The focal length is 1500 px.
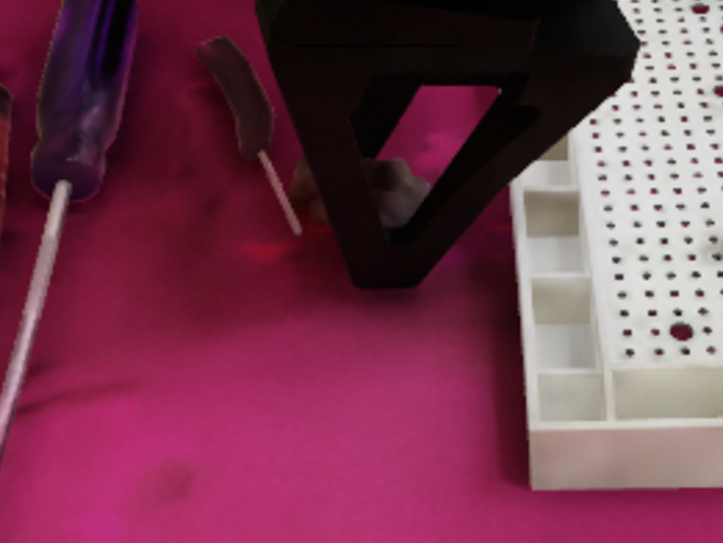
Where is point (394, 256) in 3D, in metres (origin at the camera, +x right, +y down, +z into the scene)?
(0.007, -0.003, 0.310)

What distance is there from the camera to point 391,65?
0.26m

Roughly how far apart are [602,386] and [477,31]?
0.07 meters

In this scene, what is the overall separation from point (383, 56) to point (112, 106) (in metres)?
0.12

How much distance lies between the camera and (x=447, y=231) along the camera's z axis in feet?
1.00

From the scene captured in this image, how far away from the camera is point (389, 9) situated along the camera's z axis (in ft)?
0.82

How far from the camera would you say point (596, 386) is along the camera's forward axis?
0.923ft

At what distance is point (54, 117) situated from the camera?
1.144 ft

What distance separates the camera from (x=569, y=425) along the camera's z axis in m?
0.27

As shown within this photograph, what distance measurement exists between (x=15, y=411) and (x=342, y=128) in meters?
0.09

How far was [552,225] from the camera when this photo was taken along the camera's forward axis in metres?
0.32

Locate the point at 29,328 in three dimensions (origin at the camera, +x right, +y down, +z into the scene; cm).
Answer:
(-6.8, 1.2, 30.7)

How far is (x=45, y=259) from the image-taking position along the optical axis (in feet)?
1.06

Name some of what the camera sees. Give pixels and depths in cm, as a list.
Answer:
- purple screwdriver (101, 70): 36.2 cm
